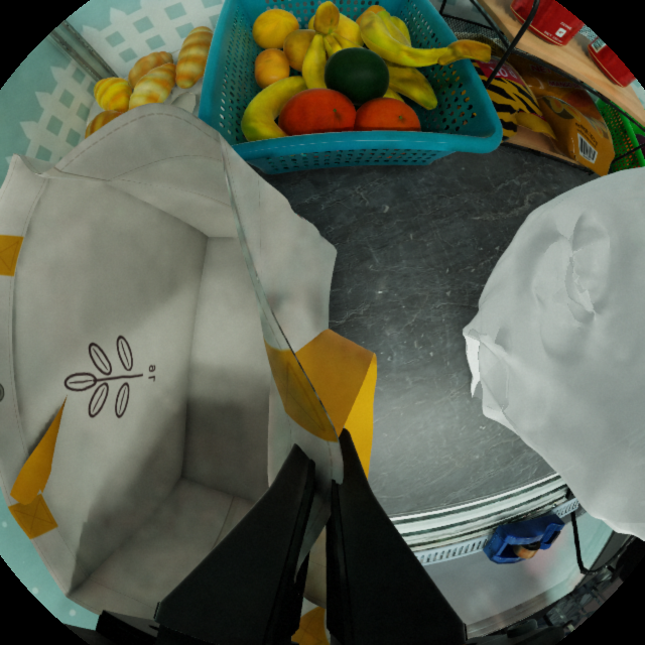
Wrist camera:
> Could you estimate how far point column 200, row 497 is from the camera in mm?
261
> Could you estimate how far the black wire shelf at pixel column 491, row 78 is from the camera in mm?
146
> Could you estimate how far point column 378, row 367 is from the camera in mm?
277
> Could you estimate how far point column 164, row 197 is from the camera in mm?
173
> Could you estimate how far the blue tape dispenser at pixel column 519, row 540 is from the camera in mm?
237
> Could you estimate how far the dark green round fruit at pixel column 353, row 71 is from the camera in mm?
176
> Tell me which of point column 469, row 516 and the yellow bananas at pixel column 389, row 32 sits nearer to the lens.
yellow bananas at pixel column 389, row 32
